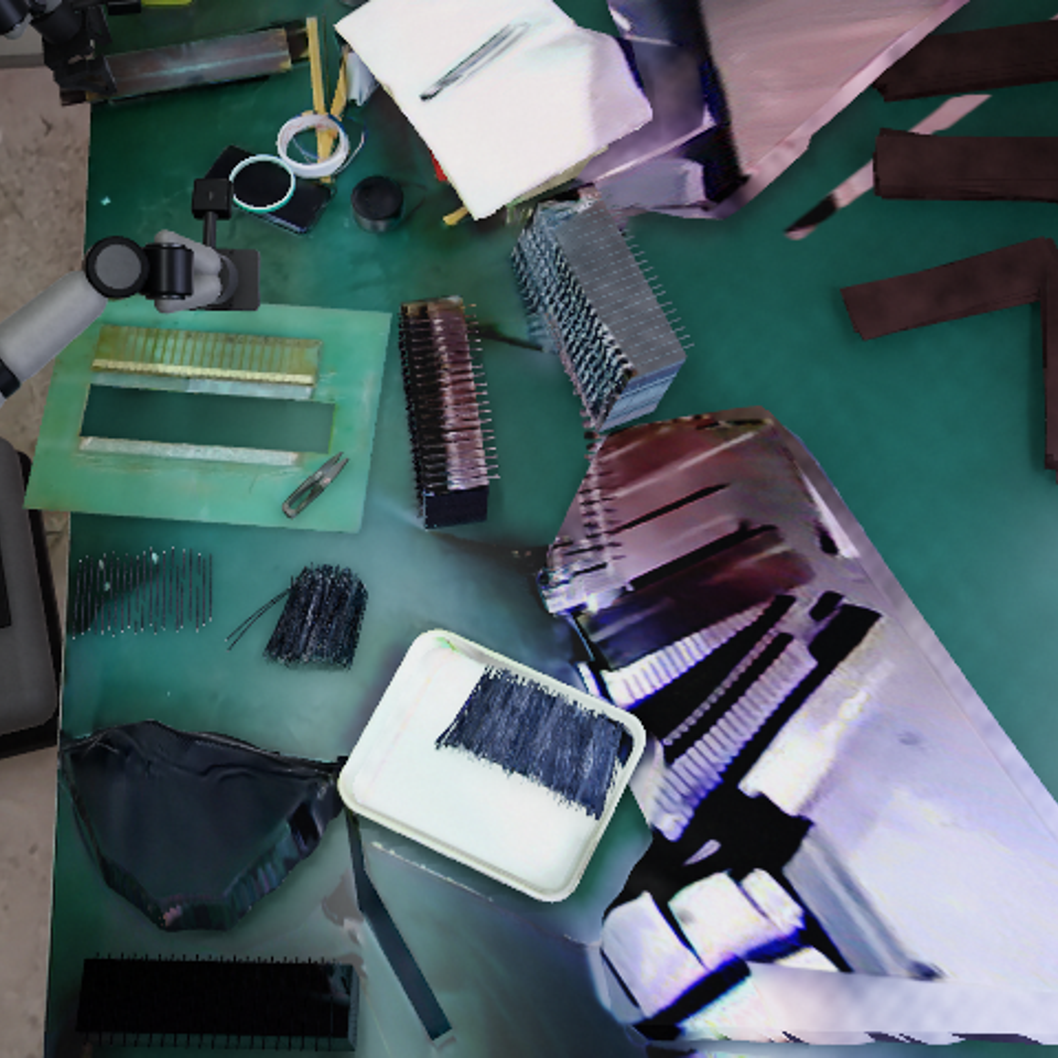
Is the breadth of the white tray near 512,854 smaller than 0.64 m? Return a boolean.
true
